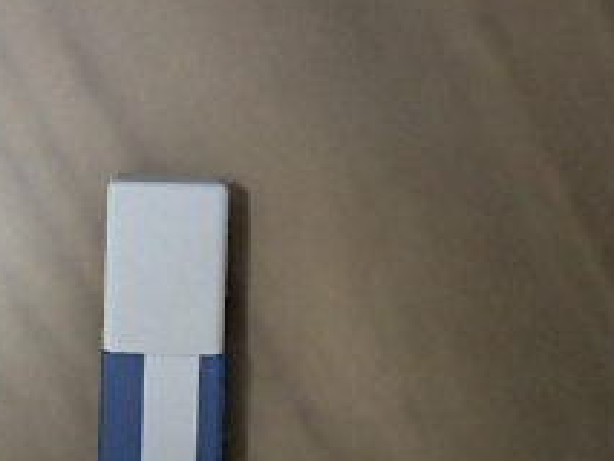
How far is the eraser @ column 183, row 234 from where the picture was taken?
15.9 centimeters
How far is the spot at column 407, row 327 from where the picture was taken?
17.0 centimeters
How far is the spot at column 557, row 200 from where the picture was taken?
16.9 centimeters
How far is the spot at column 301, row 384 from where the picture was taken?
17.0 centimeters
How far is the spot at column 520, row 350 from where the picture was taken?
17.2 centimeters
How far is the spot at column 283, row 67 from where the picture was taken?
16.4 centimeters
Could you work out the distance between the spot at column 283, row 67 and the spot at column 407, row 327?
3.0 centimeters
